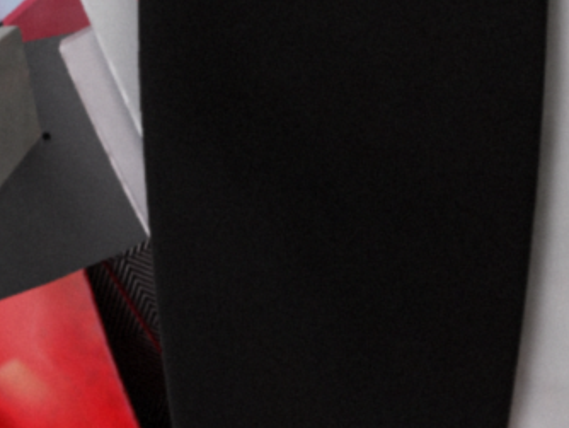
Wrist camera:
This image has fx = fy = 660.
**Question:** Tell me if the point at x=467, y=200 is nearer to the camera than 0.05 meters.
**Answer:** No

**Question:** What's the depth to the point at x=491, y=263 in metres? Use a full sentence.
**Answer:** The point at x=491, y=263 lies at roughly 0.127 meters from the camera.

**Question:** Camera-to-point at x=87, y=208 range in metres? Use a full sentence.
**Answer:** From the lens, the point at x=87, y=208 is about 0.892 meters away.

